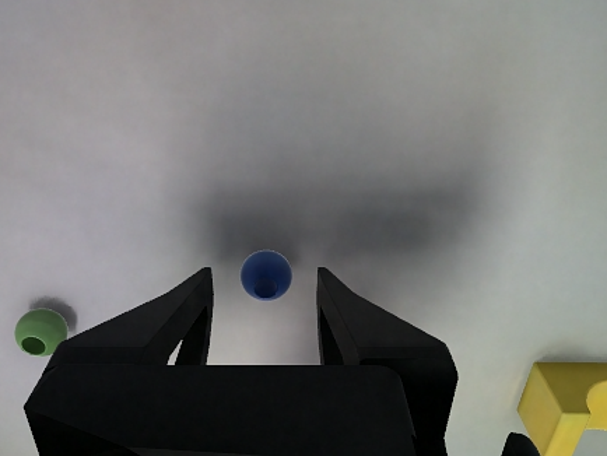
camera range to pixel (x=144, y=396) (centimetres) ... 9.4
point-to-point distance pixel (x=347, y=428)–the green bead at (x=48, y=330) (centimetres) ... 14.6
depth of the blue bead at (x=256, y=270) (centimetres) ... 17.9
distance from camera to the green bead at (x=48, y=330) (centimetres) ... 19.0
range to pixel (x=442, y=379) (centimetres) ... 10.5
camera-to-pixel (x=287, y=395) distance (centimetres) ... 9.5
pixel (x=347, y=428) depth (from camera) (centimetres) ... 8.8
